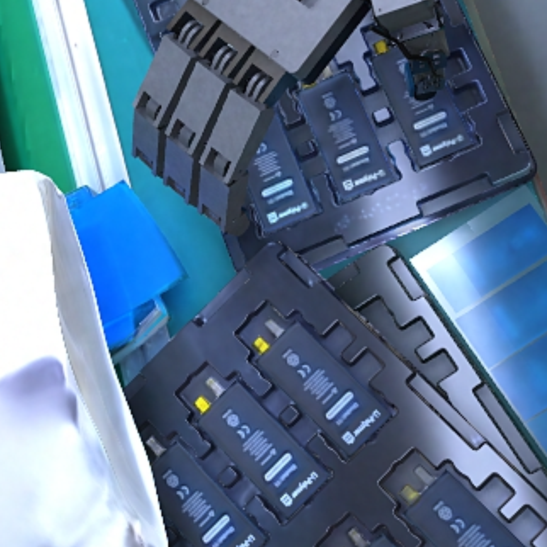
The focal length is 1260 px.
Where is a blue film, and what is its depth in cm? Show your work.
Pixel: (478, 269)
Edges: (441, 292), (545, 224)
Size in the image = √((545 − 441)² + (292 − 224)²) = 124 px
Physical size ≈ 8.9 cm
Distance = focal length × physical size ÷ size in the image = 1260 × 8.9 ÷ 124 = 90.4 cm
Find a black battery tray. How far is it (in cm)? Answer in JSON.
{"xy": [160, 383], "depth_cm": 93.3}
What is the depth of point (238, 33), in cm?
81.7
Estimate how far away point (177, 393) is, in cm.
93.2
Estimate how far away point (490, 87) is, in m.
0.932
